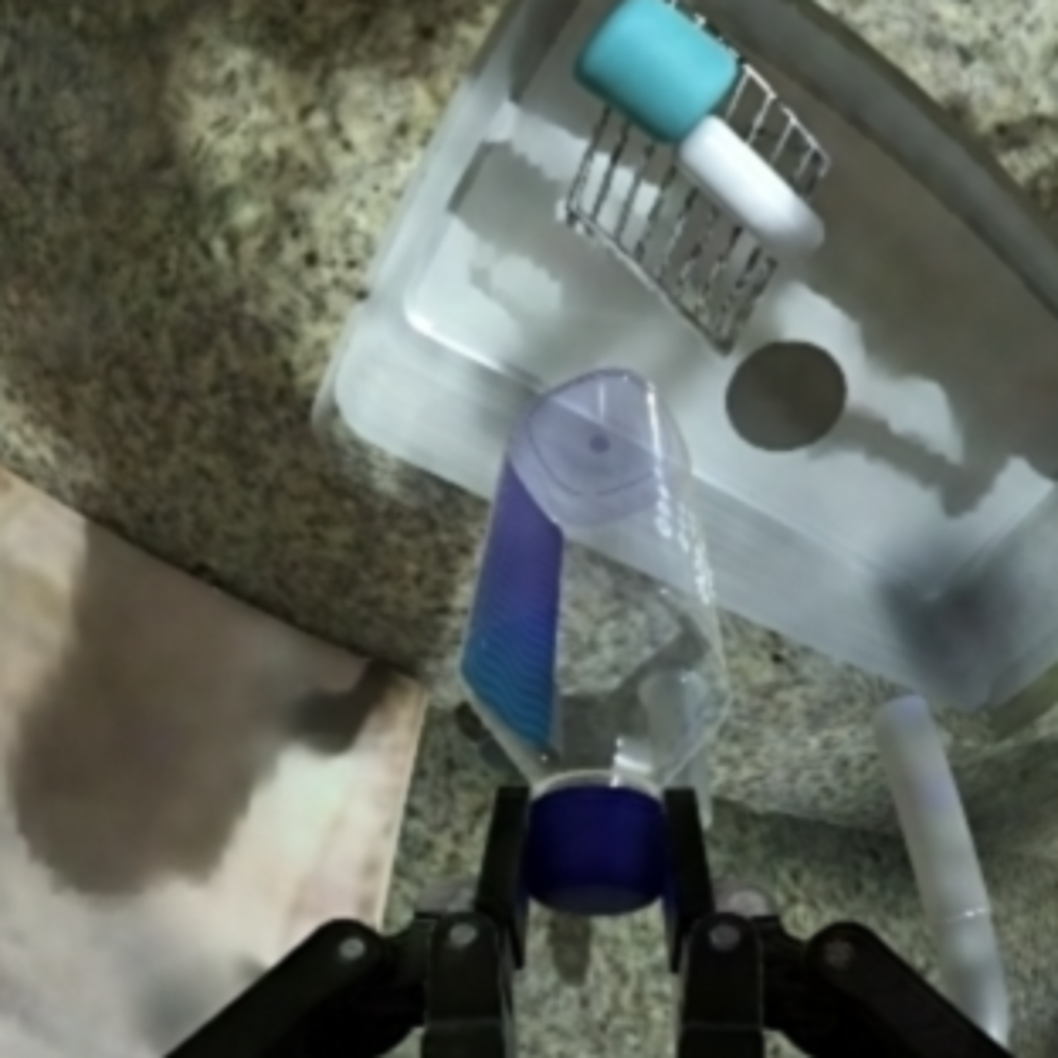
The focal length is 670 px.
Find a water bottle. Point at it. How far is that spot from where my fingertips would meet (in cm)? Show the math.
Where the fingertips would meet: pixel (596, 816), depth ≈ 13.7 cm
Water bottle: pixel (608, 523), depth ≈ 16.6 cm
Forward = object depth - fingertip depth = 16.6 - 13.7 = 2.9 cm
Right of the fingertips ≈ 0.3 cm
Down from the fingertips ≈ -6.5 cm
Total distance = √(forward² + right² + down²) = √(2.9² + 0.3² + (-6.5)²) = 7.1 cm
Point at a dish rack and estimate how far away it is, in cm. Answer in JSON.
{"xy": [717, 344], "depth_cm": 34.6}
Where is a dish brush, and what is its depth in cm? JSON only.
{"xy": [659, 96], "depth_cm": 23.1}
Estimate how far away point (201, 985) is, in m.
0.225
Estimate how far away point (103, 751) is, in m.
0.283
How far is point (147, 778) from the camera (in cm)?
29.0
